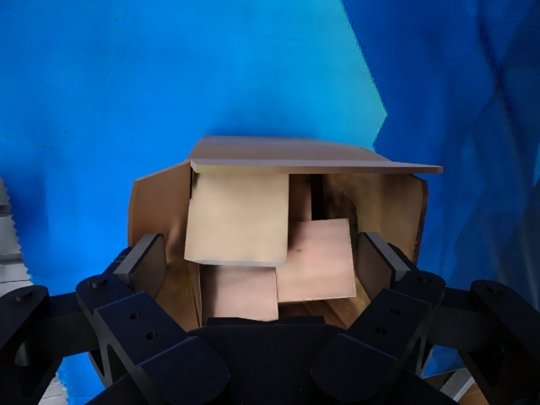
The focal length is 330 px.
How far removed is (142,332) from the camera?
0.238ft

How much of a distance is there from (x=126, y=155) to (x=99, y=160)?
0.021m

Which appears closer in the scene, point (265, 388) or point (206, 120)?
point (265, 388)

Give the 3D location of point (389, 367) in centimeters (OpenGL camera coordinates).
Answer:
(2.2, -3.0, -6.0)

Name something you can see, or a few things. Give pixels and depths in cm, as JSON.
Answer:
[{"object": "wooden block", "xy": [325, 267], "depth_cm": 20.6}]

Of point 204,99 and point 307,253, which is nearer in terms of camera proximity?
point 307,253

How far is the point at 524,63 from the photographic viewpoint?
35.8 centimetres

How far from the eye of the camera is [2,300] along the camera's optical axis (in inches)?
3.60

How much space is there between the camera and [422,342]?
0.085 meters

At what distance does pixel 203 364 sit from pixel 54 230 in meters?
0.258

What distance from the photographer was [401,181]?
17.6 cm

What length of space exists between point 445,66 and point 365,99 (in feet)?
0.307

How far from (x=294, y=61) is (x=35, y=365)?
0.874ft

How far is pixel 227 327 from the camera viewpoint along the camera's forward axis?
8.3 centimetres

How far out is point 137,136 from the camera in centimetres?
26.3

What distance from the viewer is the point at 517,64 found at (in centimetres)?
35.6

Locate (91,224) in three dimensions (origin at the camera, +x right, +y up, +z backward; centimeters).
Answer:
(-14.6, -1.8, -27.1)

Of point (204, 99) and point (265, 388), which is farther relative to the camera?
point (204, 99)
